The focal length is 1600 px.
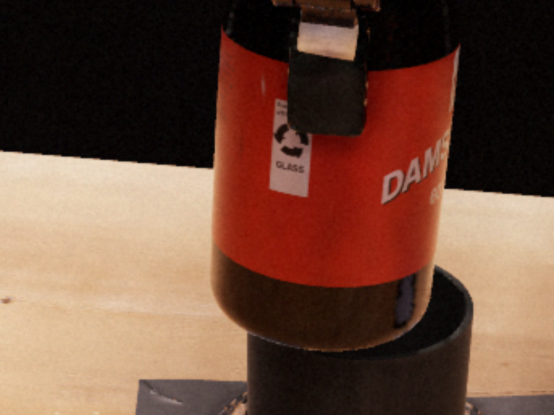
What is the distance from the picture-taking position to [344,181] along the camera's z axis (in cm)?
46.9

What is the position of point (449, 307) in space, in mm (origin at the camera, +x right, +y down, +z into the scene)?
(63, 36, 585)

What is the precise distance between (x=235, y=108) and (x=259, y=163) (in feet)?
0.06

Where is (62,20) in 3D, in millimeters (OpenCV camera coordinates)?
(-144, -126, 1074)

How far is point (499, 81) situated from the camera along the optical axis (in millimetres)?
1096

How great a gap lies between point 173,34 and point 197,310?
1.322 feet

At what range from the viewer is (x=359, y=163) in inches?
18.38

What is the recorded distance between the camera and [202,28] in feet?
3.43

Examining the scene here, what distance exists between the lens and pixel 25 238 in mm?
745

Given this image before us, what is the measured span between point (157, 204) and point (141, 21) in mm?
309

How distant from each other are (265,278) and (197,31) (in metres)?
0.58

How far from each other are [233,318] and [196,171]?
0.31 meters

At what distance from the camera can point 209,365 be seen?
649 mm

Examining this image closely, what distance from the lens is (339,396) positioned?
0.54 metres

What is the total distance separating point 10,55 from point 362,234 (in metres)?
0.66

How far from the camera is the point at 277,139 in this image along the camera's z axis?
46.8cm

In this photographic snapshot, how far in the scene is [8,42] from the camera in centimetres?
109.1

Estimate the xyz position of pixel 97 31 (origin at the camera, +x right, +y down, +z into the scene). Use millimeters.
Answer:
(-120, -118, 1073)
